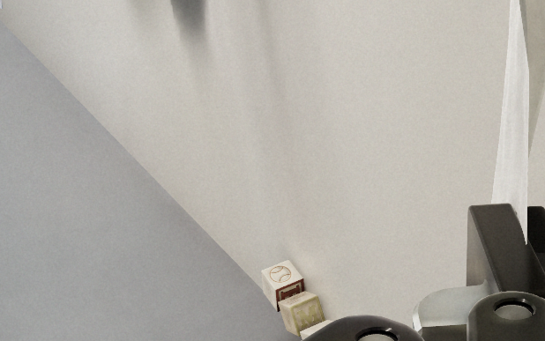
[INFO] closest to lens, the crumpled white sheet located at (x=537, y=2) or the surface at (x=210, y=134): crumpled white sheet located at (x=537, y=2)
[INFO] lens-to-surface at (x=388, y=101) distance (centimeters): 65
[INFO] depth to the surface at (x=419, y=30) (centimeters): 58
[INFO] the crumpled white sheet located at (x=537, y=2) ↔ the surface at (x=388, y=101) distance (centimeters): 45
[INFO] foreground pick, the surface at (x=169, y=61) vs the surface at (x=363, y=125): surface at (x=363, y=125)
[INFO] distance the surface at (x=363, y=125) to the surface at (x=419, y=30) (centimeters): 12
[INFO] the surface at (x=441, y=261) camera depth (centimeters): 65
